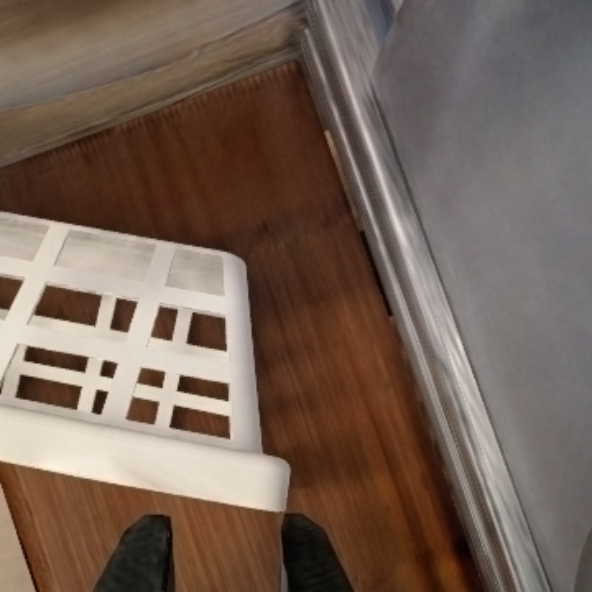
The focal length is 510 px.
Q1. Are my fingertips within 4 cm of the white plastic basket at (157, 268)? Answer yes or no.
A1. No

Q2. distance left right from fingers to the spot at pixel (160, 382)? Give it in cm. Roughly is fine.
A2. From here, 3 cm left.

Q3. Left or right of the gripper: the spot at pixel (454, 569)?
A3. Confirmed: right.

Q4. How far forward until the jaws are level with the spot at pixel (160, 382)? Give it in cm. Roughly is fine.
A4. It's 7 cm.

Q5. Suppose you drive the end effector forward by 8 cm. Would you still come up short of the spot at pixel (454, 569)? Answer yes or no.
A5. No

